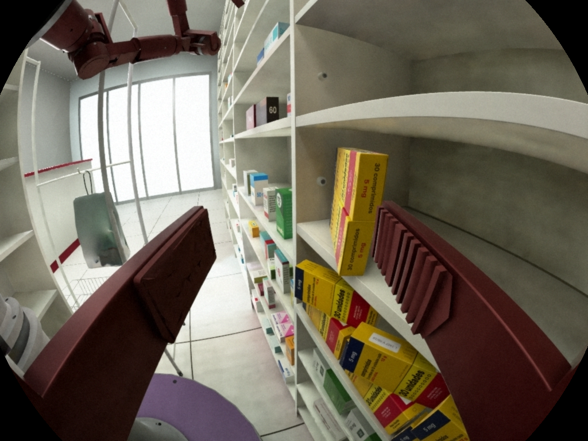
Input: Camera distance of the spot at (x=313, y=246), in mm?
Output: ~261 millimetres.
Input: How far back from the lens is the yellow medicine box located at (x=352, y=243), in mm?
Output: ~172 millimetres.
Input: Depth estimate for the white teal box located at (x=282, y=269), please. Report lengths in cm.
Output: ~45.1 centimetres.
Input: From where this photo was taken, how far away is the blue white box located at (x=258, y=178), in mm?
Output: ~600 millimetres.
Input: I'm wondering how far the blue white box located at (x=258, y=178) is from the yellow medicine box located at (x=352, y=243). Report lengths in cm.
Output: ~47.1 centimetres.
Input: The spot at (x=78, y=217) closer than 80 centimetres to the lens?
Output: Yes.
